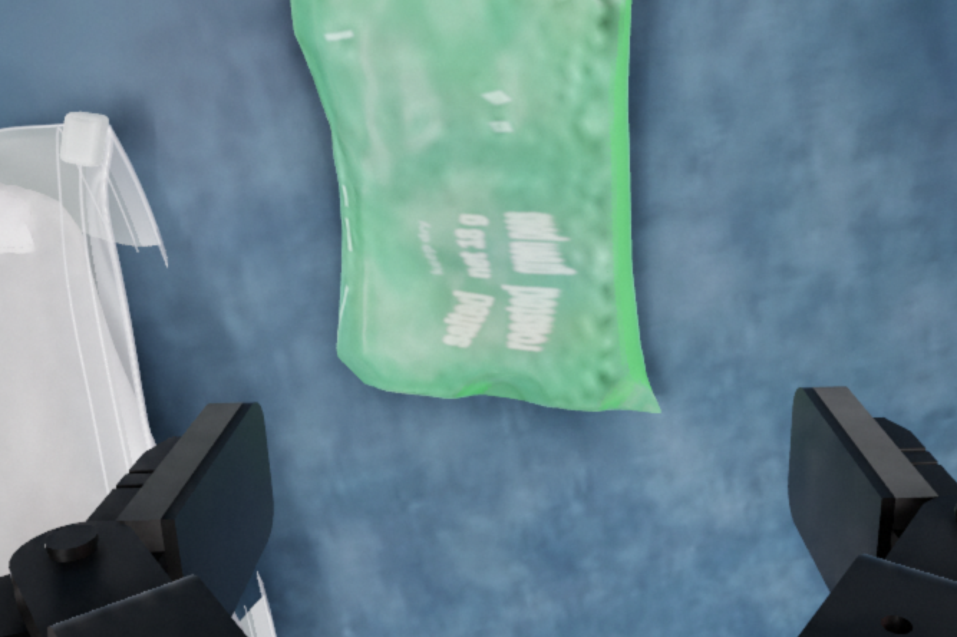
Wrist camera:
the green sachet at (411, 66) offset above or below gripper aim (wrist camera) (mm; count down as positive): -53
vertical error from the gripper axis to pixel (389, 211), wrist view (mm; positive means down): -25
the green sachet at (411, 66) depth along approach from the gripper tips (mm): 54
